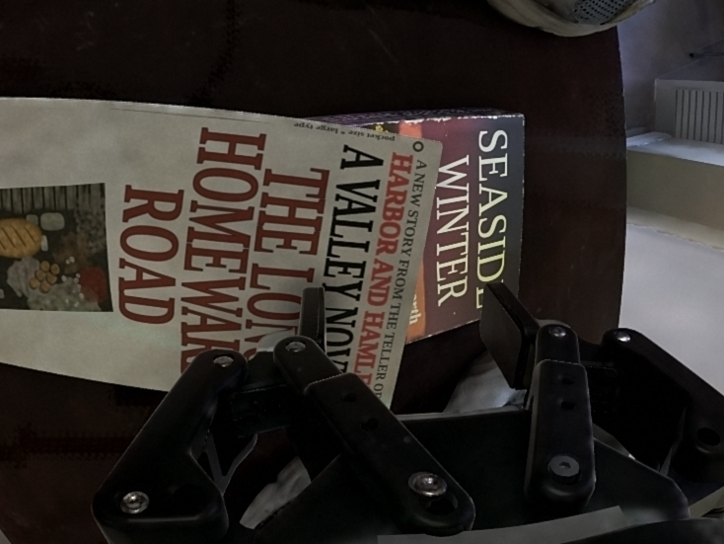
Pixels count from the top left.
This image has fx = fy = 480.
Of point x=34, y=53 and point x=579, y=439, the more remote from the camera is point x=34, y=53.
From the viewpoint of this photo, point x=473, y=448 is 0.088 m away.
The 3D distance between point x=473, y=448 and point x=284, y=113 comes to 0.168 m.
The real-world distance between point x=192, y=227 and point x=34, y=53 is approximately 0.106 m.
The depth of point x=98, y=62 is 0.162 m.
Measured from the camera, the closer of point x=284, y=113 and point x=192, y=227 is point x=192, y=227.
